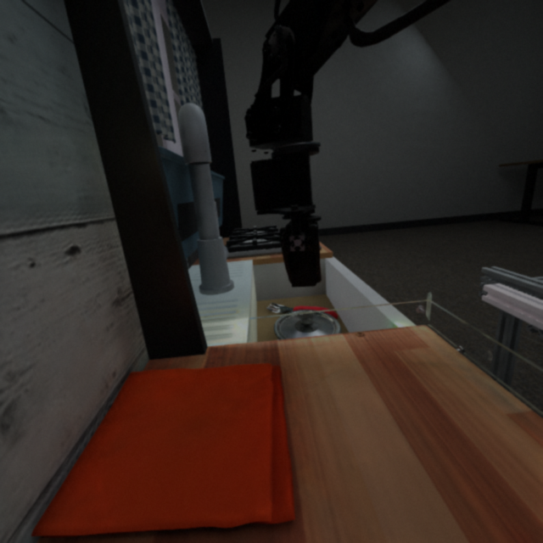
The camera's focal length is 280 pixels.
Depth comparison between point <232, 395> and point <115, 482>: which is farther? Answer in a sentence.

My answer is point <232, 395>.

Depth comparison between the orange cloth located at <187, 431> and the tap spout located at <206, 213>: which is farther? Answer in a sentence.

My answer is the tap spout.

Depth comparison between point <149, 534> and point <265, 364>: which is farther? Answer in a sentence.

My answer is point <265, 364>.

Depth comparison between point <288, 138> and point <109, 413>: which is farther? Answer in a sentence.

My answer is point <288, 138>.

If I'm looking through this camera, how far away is point <265, 480>? Tell me briefly.

Somewhere near 121 mm.

